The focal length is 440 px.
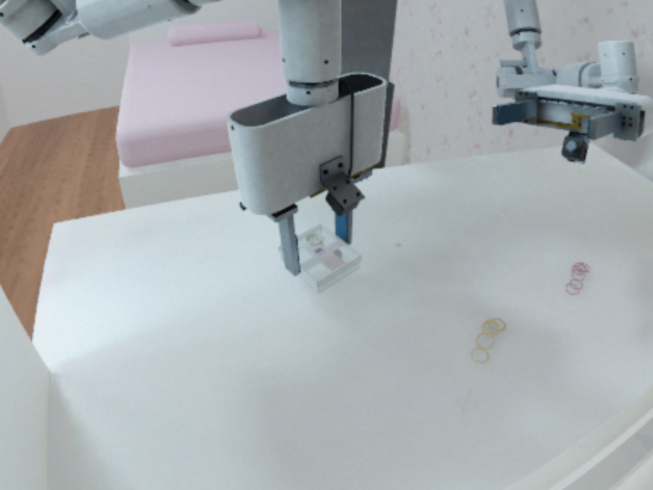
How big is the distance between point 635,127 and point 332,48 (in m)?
0.315

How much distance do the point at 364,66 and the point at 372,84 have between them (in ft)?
1.233

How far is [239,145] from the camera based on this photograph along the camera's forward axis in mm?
343

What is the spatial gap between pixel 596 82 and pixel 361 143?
0.449 meters

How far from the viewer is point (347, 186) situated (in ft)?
1.329

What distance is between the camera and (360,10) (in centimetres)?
66.3

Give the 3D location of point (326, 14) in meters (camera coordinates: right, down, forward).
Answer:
(-0.001, -0.177, 0.305)

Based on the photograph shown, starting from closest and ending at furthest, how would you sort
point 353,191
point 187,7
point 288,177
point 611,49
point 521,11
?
point 187,7 < point 288,177 < point 353,191 < point 611,49 < point 521,11

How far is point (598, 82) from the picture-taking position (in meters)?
0.557

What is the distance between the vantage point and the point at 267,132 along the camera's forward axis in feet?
1.095

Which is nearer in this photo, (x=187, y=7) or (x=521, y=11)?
(x=187, y=7)

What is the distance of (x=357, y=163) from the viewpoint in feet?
1.399

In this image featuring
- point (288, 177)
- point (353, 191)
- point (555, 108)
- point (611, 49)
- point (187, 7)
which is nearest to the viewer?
point (187, 7)

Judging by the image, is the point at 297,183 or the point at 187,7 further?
the point at 297,183

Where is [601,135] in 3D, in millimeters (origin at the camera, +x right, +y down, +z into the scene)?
(248, -97, 333)

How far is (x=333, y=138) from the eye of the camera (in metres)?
0.385

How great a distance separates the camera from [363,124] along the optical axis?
1.315 ft

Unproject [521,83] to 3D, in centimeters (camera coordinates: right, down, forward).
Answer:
(37.6, -31.0, 74.7)

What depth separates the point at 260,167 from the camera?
1.154ft

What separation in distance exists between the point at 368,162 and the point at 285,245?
0.120m

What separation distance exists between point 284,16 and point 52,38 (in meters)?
0.225

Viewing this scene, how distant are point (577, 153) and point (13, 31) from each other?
1.948ft

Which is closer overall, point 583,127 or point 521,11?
point 583,127
